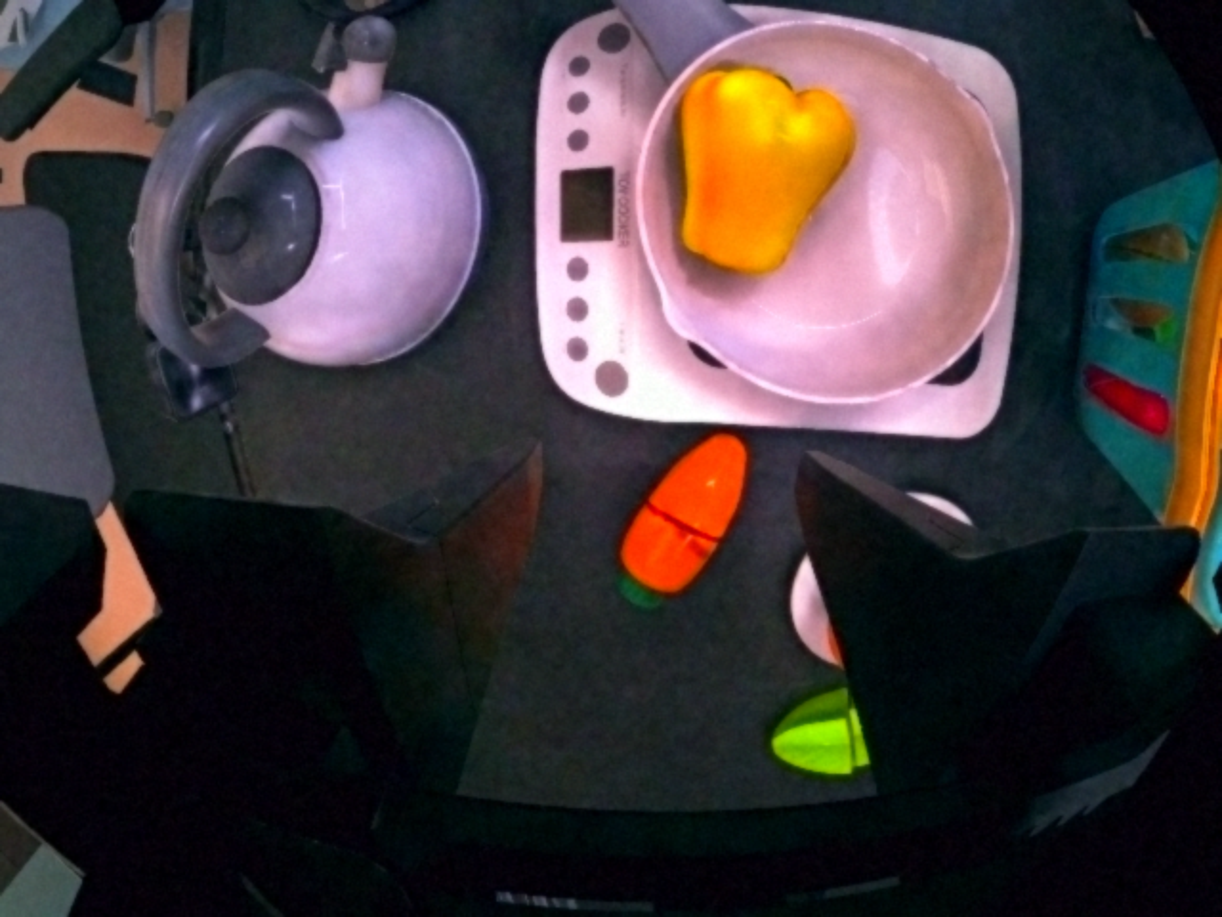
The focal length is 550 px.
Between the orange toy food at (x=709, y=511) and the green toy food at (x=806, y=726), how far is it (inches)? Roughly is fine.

6

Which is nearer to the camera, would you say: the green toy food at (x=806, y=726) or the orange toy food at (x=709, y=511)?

orange toy food

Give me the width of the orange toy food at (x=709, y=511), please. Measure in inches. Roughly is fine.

1

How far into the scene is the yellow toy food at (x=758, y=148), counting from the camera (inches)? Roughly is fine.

5

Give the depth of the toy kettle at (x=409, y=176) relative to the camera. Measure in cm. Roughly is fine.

16

